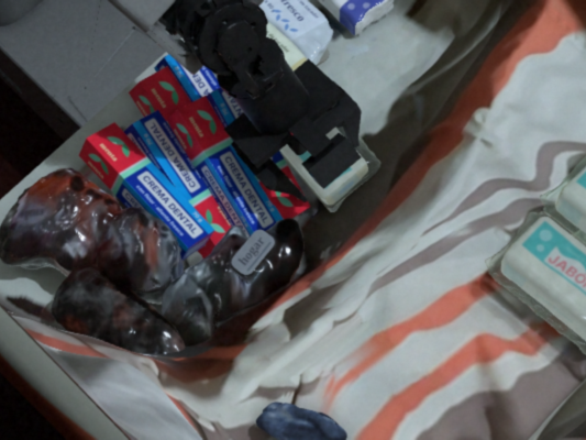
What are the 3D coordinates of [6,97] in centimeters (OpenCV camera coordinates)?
(-44.0, -18.8, 187.6)

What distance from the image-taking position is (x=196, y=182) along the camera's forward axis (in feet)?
3.806

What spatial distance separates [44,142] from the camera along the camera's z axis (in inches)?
72.57

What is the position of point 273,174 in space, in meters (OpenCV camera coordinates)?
(-0.018, -0.041, 1.107)

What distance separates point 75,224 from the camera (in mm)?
1122

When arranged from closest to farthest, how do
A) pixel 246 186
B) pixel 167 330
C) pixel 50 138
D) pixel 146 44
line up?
pixel 167 330 < pixel 246 186 < pixel 146 44 < pixel 50 138

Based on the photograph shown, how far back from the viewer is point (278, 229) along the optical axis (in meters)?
1.122

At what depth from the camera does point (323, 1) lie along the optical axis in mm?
1247

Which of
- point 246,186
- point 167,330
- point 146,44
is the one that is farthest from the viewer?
point 146,44

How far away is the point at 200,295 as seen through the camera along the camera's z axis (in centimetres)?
110.1

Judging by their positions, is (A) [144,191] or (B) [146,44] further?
(B) [146,44]

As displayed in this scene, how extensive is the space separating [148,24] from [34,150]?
2.964 feet

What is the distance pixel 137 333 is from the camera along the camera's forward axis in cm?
108.6

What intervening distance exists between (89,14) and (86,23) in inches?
0.55

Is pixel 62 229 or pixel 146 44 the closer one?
pixel 62 229

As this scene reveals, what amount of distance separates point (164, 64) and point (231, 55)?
0.665 ft

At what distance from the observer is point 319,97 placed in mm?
1094

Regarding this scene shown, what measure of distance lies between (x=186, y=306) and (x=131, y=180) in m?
0.128

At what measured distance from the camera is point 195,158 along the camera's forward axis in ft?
3.802

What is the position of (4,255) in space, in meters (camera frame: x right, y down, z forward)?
(-0.266, 0.033, 1.131)

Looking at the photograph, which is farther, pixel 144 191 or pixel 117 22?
pixel 117 22

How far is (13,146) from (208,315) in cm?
84.7

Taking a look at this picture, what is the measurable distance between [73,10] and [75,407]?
1.062 metres
